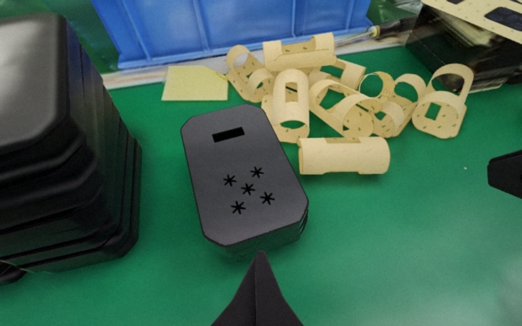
What's the left-right and up-down distance between where the gripper is pointing and the spot at pixel 240,89 (inches)? Positive means right and down. -1.5, -1.3
How should I move — left/right, up/down — so the gripper aims at the spot at pixel 421,88 (inches)? Positive means right and down. +7.8, -1.6
Is the black case at 242,158 right of the gripper or left of it? left
find the forward offset of the black case at 242,158 from the fingertips along the tool axis
I need it in inches. 5.4
Does the spot at pixel 336,155 appear on the left or right relative to the tool tip? right
What is the forward (approach-axis) distance from the jaw tips to the spot at pixel 336,155 (inches)? 6.4
